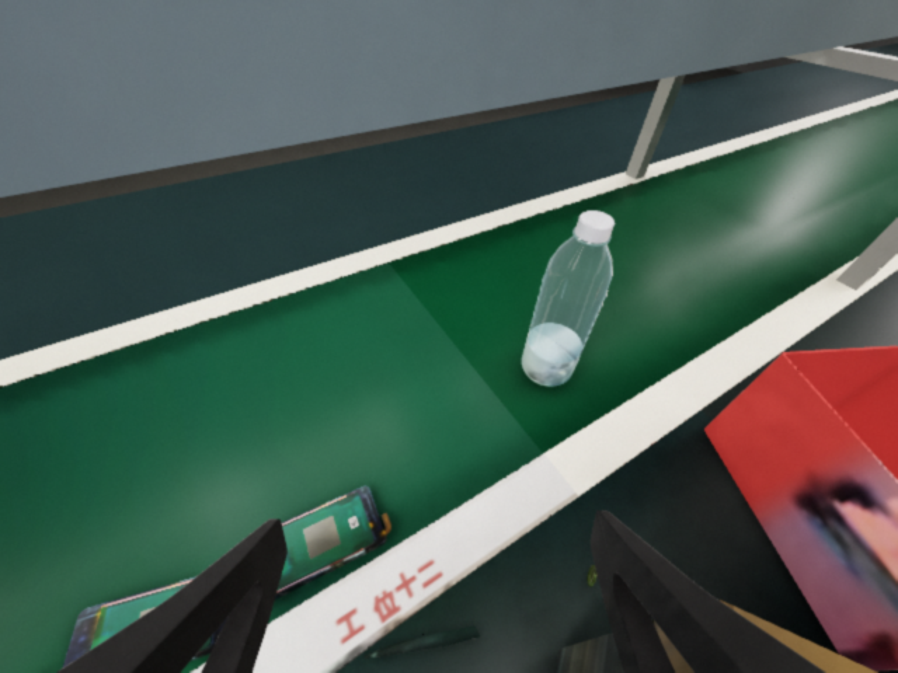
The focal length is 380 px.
[request] The gripper should point straight at the green circuit board near (320, 543). How far must it move in each in-plane direction in inches?
[reply] 4.3 to the left / 7.9 down
[request] Distance of the clear plastic bottle near (577, 292) from the gripper fingertips in inches?
[reply] 11.4
[request] How far is the green circuit board near (320, 543) in front of your fingers, counting only the direction they point in inches?
[reply] 6.2
[request] How far sideways, vertically and forward or back is the point at (114, 77) from the tool tip in inches?
[reply] 6.7 to the left / 5.6 up / 6.0 forward
[request] Distance and direction, both horizontal and vertical, from the gripper's aim to the point at (389, 560) in inches?
[reply] 1.9 to the left / 8.6 down
